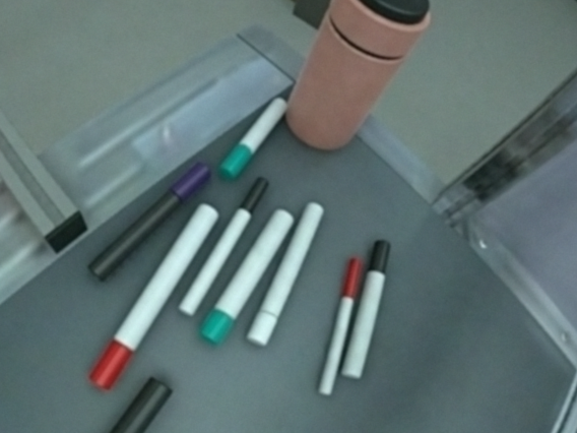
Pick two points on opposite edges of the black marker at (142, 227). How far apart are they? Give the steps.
True span ≈ 11.3 cm
Endpoints: (93, 275), (207, 166)
Span in the image = sqrt((207 - 93)^2 + (275 - 166)^2) = 158 px
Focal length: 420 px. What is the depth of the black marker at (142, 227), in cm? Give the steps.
Distance = focal length * true span / span in the image = 420 * 11.3 / 158 = 30.0 cm
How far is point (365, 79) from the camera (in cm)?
27.0
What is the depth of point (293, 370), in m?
0.264
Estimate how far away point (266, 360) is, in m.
0.265
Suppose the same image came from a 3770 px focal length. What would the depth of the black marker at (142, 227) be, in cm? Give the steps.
Distance = focal length * true span / span in the image = 3770 * 11.3 / 158 = 269.6 cm
